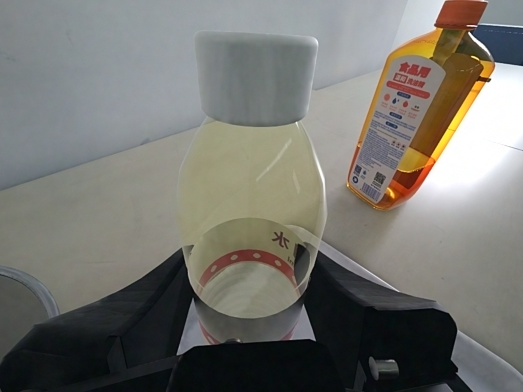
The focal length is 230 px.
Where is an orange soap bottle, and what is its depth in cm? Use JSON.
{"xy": [425, 76], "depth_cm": 22.9}
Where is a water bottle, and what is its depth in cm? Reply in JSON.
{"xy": [253, 188], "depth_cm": 5.7}
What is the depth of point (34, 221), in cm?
30.0
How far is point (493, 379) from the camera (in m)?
0.184
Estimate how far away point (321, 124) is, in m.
0.563
